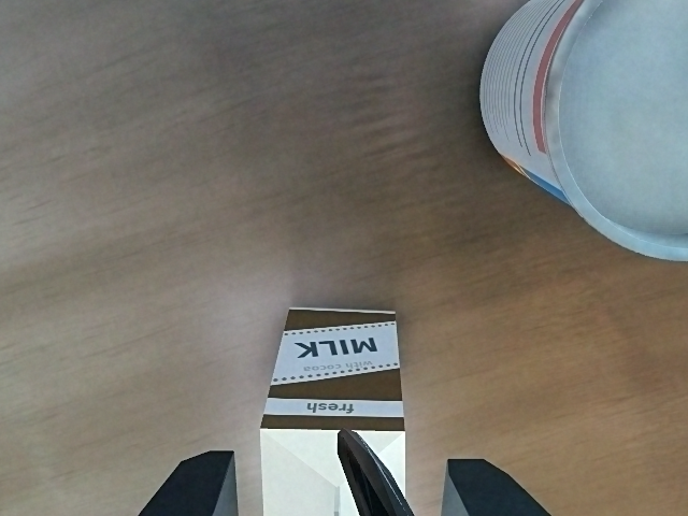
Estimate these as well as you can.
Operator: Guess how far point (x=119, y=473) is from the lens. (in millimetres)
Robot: 251
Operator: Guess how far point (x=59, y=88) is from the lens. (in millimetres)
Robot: 213
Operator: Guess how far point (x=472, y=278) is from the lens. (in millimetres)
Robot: 227
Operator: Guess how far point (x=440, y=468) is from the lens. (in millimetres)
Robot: 248
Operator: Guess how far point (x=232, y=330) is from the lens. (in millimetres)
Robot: 234
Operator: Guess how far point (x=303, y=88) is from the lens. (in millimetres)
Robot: 211
